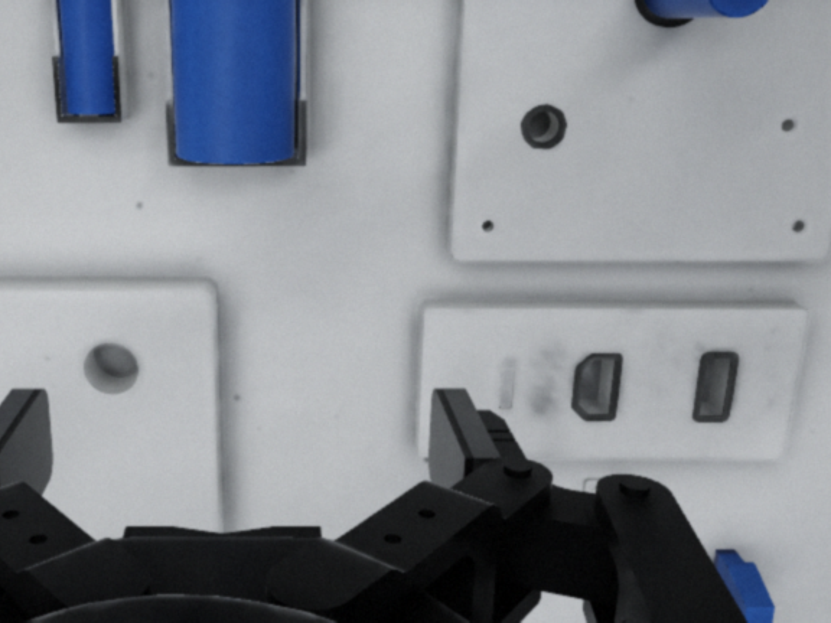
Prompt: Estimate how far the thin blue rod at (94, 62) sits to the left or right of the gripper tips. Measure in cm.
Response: 4.2 centimeters to the left.

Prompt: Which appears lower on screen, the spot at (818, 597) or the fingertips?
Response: The spot at (818, 597).

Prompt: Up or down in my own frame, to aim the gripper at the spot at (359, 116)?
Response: Up.

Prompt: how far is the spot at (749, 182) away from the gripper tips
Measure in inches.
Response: 6.5 inches.

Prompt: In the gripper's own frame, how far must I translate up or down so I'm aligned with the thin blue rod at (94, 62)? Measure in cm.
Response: 7.7 centimeters up.

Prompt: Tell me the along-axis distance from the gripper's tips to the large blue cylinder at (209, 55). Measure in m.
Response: 0.048 meters.

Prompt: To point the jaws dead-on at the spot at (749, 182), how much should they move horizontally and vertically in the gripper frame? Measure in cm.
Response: 14.4 centimeters to the right / 4.3 centimeters up.

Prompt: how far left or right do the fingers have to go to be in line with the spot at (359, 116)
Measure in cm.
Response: 3.2 centimeters to the right.

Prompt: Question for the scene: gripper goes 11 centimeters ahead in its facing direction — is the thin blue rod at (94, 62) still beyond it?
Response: No.

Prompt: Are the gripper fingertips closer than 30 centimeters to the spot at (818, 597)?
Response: Yes.

